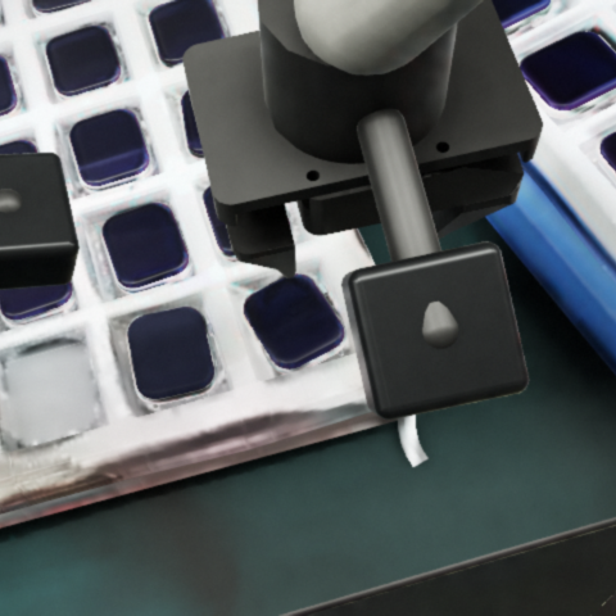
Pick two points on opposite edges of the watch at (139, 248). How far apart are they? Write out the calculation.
True span ≈ 3.8 cm
Endpoints: (107, 259), (183, 235)
Span in pixels = √((183 - 107)² + (259 - 235)²) = 80 px
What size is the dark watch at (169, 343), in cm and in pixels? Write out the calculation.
True span ≈ 4.4 cm
Endpoints: (162, 310), (183, 399)
Span in pixels = √((183 - 162)² + (399 - 310)²) = 91 px
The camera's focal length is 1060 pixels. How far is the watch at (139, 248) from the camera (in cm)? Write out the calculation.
Distance = focal length · true span / span in pixels = 1060 · 3.8 / 80 = 50.4 cm
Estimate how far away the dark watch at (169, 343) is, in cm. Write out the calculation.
Distance = focal length · true span / span in pixels = 1060 · 4.4 / 91 = 51.3 cm
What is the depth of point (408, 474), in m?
0.49
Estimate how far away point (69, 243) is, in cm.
33.7
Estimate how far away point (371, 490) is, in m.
0.49
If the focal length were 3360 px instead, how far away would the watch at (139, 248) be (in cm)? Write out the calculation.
Distance = focal length · true span / span in pixels = 3360 · 3.8 / 80 = 159.6 cm
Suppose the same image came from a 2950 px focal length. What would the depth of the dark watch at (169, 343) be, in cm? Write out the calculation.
Distance = focal length · true span / span in pixels = 2950 · 4.4 / 91 = 142.6 cm
